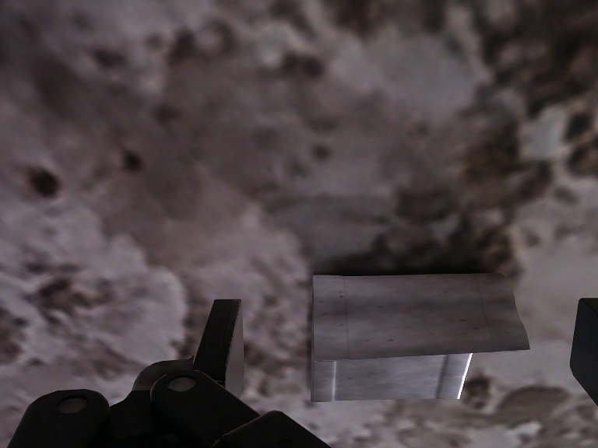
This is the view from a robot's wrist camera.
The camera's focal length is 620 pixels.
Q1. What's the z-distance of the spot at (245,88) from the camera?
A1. Somewhere near 14.7 cm.

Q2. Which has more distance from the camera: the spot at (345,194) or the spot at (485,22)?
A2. The farther one is the spot at (345,194).

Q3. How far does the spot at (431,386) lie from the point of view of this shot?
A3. The spot at (431,386) sits about 22.0 cm away.

